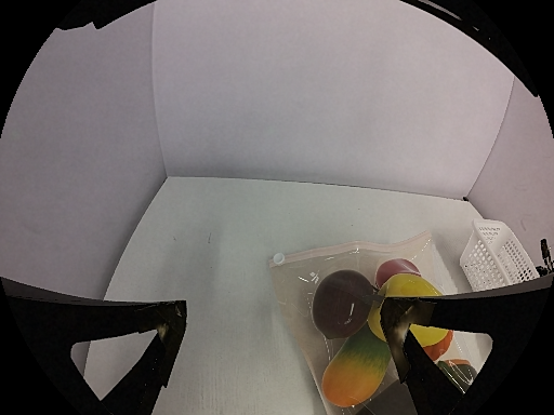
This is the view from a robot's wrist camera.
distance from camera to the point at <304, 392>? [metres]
0.150 m
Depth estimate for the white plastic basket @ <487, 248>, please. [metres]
0.205 m
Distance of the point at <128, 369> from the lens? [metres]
0.130 m
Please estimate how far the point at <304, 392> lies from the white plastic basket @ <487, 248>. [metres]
0.383 m
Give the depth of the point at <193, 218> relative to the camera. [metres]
0.342 m
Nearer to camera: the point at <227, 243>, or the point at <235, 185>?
the point at <227, 243>
